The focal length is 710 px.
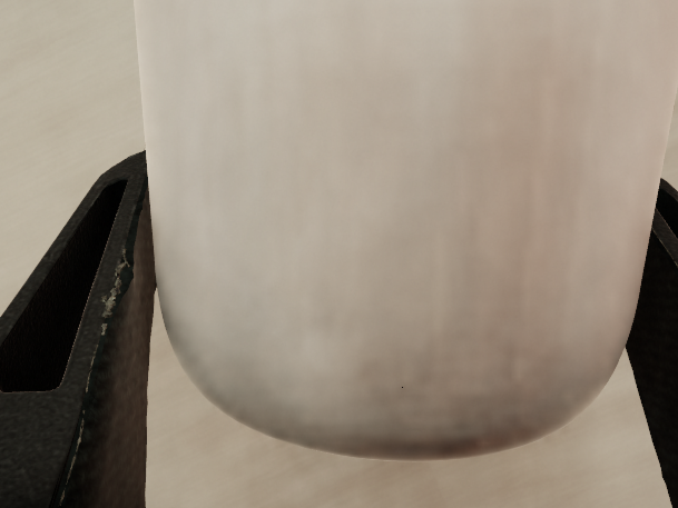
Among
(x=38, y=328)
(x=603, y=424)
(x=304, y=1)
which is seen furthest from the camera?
(x=603, y=424)

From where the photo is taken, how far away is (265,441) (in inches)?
8.90

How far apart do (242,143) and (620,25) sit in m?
0.039

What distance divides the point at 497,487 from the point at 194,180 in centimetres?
17.9

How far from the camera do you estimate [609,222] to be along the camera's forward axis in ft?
0.254

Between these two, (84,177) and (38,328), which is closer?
(38,328)

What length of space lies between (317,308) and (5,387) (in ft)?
0.127

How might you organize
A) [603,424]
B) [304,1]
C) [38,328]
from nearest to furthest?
[304,1], [38,328], [603,424]

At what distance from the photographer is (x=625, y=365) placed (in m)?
0.224

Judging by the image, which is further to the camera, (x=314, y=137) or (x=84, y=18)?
(x=84, y=18)

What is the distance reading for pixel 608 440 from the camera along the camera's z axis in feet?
0.734

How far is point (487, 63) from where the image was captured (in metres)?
0.066

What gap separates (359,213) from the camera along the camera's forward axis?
0.070 meters

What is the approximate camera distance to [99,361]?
78mm

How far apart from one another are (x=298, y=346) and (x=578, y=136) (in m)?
0.036

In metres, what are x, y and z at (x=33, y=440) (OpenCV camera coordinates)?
(-0.030, 0.018, 0.069)

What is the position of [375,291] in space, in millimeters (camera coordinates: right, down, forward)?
(4, 4, 72)

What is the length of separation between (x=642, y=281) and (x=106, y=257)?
7.5 cm

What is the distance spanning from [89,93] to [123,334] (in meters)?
0.165

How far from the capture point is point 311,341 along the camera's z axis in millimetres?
76

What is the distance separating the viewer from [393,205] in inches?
2.75

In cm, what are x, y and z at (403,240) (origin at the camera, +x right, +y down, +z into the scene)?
(0.6, -0.1, 7.1)

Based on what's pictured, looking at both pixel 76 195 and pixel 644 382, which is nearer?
pixel 644 382
